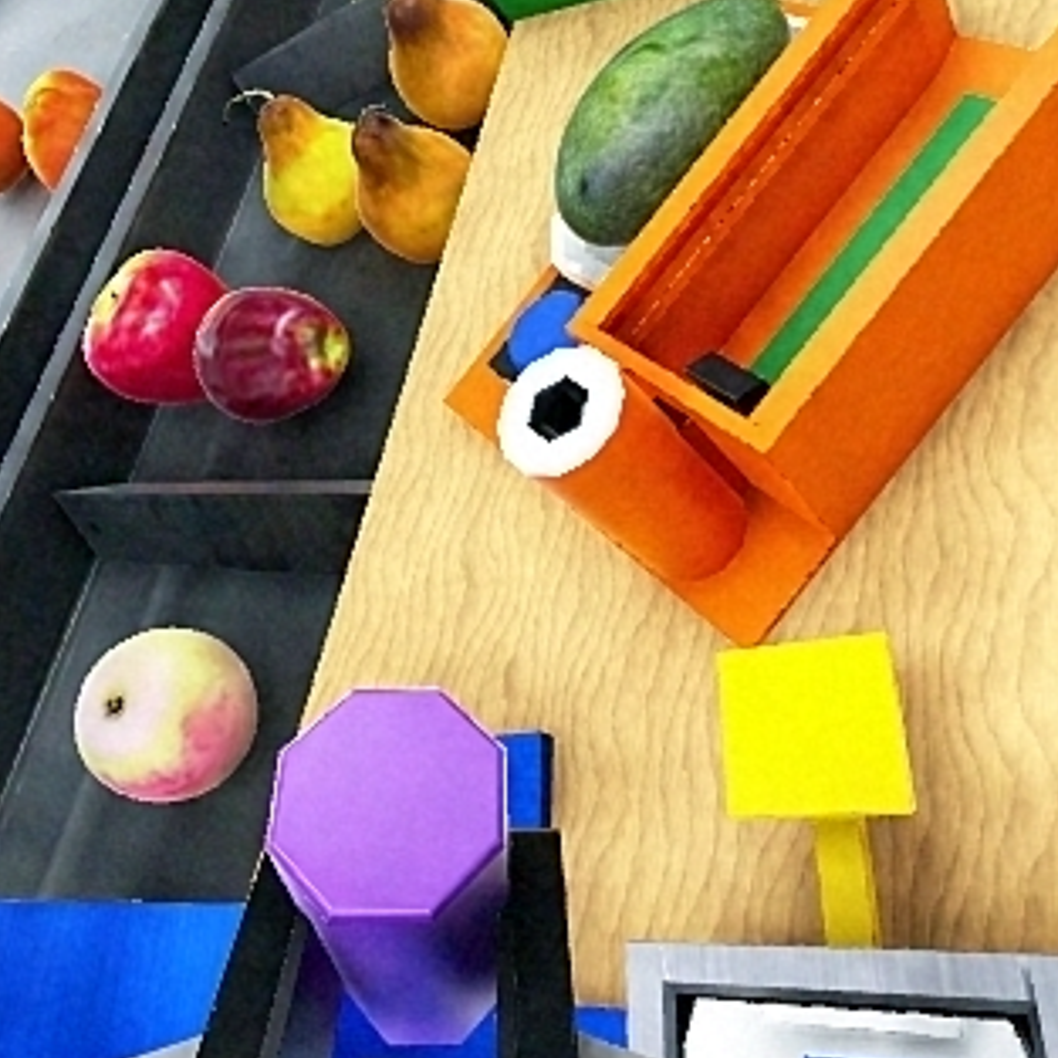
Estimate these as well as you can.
1. Does a 4.4 cm opening suffice to grasp the pink yellow apple near (143,694) across its width?
no
2. please estimate depth for the pink yellow apple near (143,694)
I need it in centimeters. Digits only.
43.5
3. between the orange holder near (850,245) and the yellow pear near (329,218) which is further from camera
yellow pear
4. From this vantage point, how far off is the divider near (248,512)? I need it in centimeters. Digits only.
50.3
